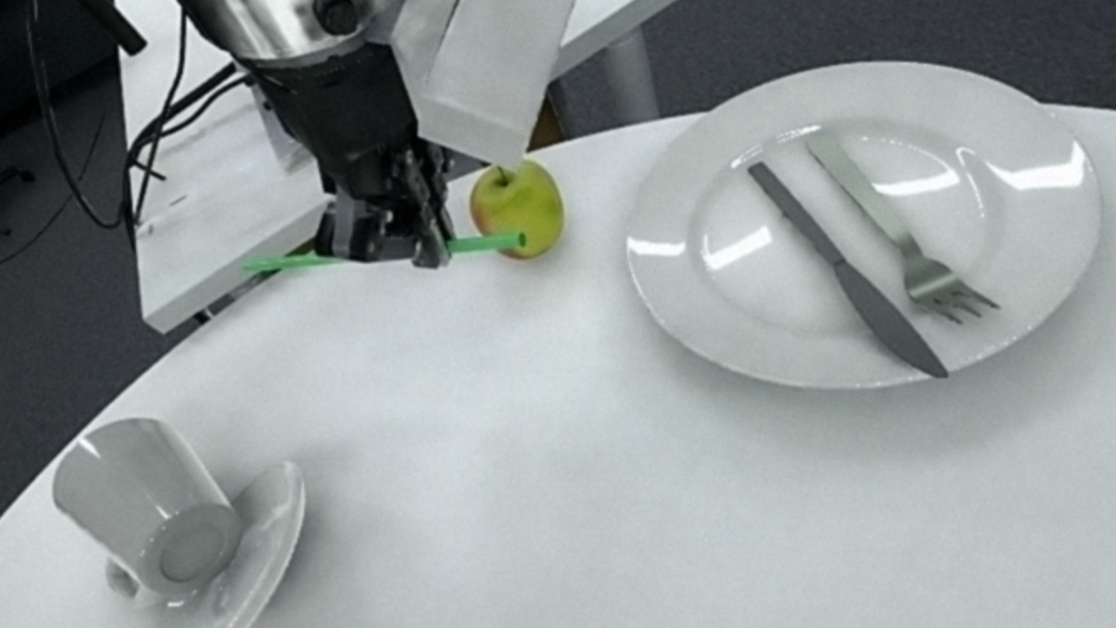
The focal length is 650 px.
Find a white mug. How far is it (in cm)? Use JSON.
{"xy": [183, 529], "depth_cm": 39.1}
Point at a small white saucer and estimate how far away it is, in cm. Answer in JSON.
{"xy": [272, 504], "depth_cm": 43.7}
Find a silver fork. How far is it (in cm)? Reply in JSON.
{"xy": [925, 279], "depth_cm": 36.0}
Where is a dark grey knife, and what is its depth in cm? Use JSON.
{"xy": [896, 324], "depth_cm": 33.6}
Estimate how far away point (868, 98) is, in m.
0.43
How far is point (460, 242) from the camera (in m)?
0.38
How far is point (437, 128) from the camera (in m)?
0.21
